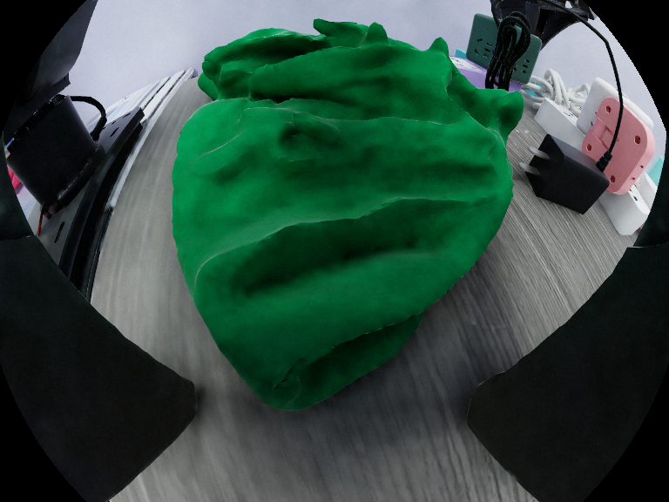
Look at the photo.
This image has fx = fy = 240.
the black adapter at [561, 186] lateral displacement from the jaws (inches; count right as positive): +5.3
the green cloth at [303, 145] from fingertips, gripper axes (inches; count right and up and forward as positive): (-0.4, +3.2, +0.8)
sideways offset of the spot at [436, 319] from fingertips (inches; count right as positive): +1.5
